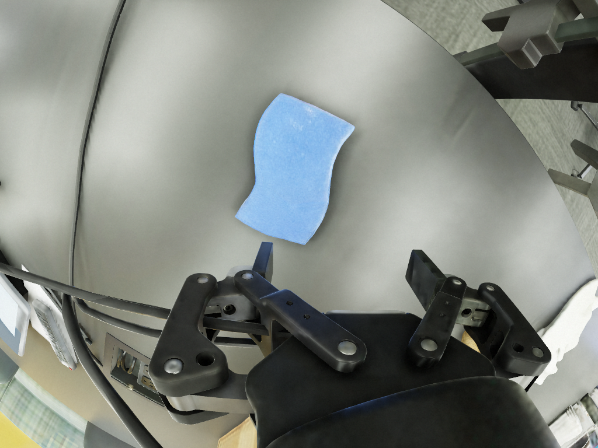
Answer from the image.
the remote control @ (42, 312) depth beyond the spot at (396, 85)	0.09 metres
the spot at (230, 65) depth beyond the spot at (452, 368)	0.12 metres
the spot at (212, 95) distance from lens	0.20 metres
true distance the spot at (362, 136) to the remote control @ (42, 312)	0.55 metres
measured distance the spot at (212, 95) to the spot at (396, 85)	0.16 metres
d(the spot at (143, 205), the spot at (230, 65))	0.16 metres
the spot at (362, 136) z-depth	0.21 metres
